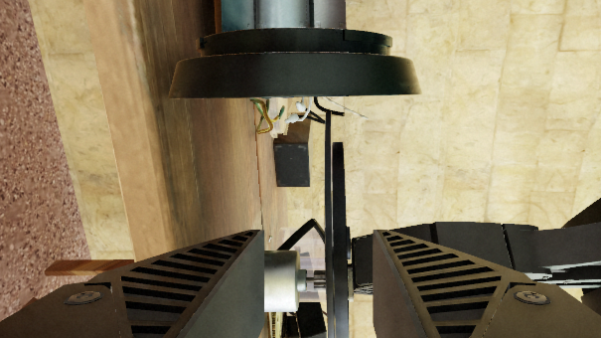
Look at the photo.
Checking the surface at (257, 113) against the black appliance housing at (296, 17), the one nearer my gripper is the black appliance housing.
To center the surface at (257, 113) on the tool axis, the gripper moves 8.1 cm to the left and 7.0 cm up.
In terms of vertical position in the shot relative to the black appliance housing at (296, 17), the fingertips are further down.
